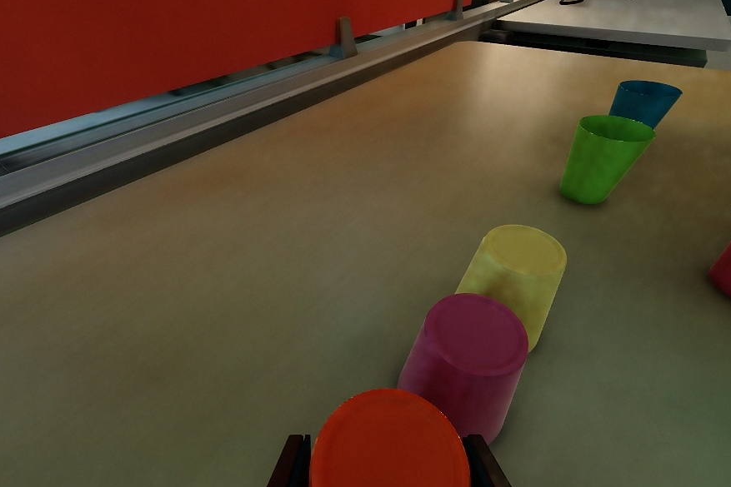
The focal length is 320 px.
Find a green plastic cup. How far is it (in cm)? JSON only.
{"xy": [593, 168], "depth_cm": 36.0}
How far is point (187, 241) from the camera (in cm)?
35.2
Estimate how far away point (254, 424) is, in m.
0.217
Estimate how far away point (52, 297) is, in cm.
29.7
